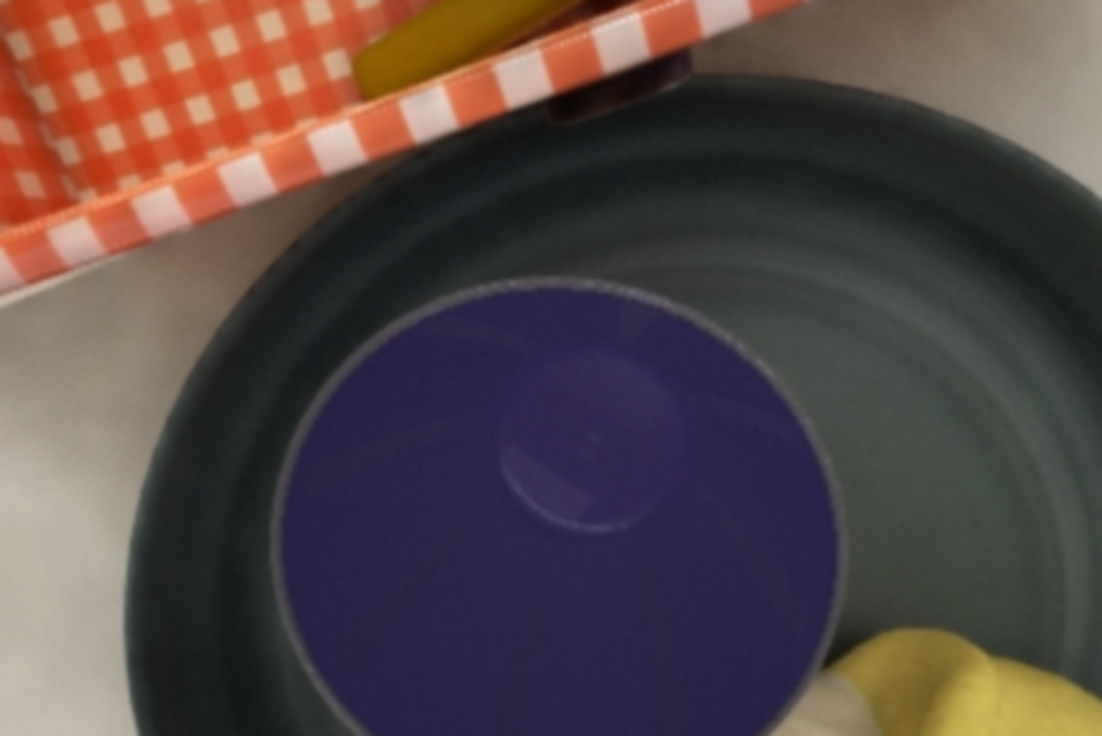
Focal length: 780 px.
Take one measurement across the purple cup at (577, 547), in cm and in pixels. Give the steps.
True size ≈ 8.0 cm
Endpoints: (270, 547), (848, 547)
Apparent size = 848 − 270 = 578 px
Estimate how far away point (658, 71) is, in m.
0.099
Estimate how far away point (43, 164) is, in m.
0.164
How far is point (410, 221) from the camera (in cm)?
15.3
